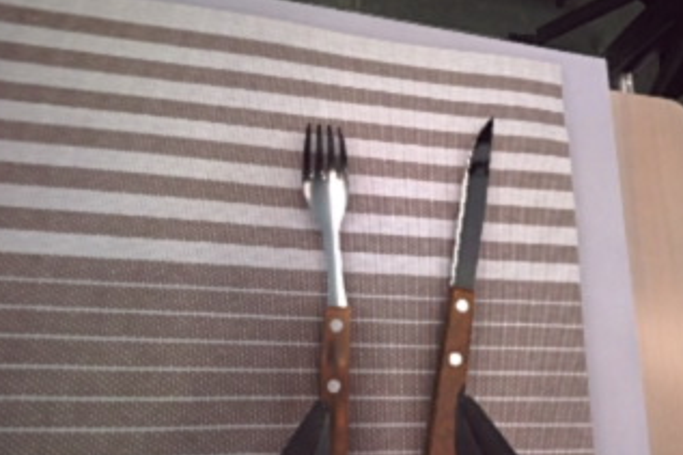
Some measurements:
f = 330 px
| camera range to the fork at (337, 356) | 0.153 meters |
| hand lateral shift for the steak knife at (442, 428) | right: 0.026 meters |
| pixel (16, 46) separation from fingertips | 0.261 meters |
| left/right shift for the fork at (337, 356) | left: 0.025 meters |
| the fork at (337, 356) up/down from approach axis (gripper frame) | down: 0.027 meters |
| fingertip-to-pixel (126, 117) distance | 0.199 meters |
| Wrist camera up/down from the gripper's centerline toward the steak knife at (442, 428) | down |
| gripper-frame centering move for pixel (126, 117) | left: 0.138 meters, up: 0.068 meters |
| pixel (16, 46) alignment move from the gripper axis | left: 0.194 meters, up: 0.100 meters |
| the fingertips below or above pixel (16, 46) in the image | below |
